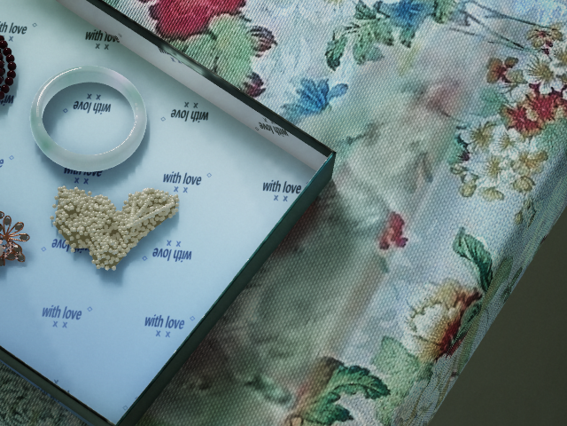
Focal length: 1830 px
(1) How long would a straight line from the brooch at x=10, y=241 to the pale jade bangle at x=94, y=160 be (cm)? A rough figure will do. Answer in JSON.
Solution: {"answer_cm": 7}
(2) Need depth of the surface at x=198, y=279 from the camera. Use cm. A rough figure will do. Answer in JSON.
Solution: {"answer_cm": 108}
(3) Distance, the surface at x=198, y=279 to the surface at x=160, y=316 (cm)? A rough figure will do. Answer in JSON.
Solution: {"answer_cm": 3}
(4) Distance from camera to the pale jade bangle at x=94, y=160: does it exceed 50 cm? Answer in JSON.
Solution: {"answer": true}
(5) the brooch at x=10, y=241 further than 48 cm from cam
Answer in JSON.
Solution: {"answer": true}
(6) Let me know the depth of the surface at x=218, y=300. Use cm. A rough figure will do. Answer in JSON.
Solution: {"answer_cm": 104}
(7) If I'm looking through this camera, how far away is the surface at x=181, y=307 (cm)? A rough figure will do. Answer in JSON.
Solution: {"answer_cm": 108}
